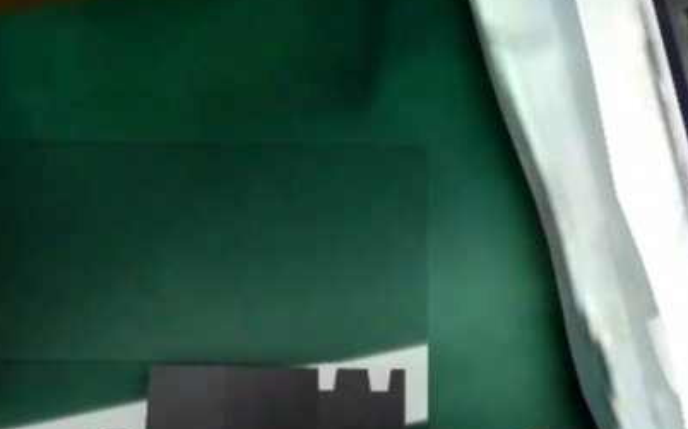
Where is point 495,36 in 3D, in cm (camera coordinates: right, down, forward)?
(4.3, -5.1, 23.7)

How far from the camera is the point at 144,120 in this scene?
0.805ft

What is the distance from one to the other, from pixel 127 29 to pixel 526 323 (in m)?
0.146

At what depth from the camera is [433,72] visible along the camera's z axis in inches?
9.75

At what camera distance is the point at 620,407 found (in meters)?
0.220

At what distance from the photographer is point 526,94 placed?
0.234m

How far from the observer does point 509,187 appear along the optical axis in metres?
0.242

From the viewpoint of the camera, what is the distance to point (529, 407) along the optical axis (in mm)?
232

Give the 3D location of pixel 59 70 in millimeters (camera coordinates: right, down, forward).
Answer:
(-85, -43, 248)

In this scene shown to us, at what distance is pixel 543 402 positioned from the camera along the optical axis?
0.232 metres

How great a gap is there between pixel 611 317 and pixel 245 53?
0.423ft

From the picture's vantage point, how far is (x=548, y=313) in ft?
0.774

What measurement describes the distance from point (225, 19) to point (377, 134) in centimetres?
5.8

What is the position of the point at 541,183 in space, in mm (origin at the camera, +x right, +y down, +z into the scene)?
(55, -9, 230)

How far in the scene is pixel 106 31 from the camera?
0.250 metres
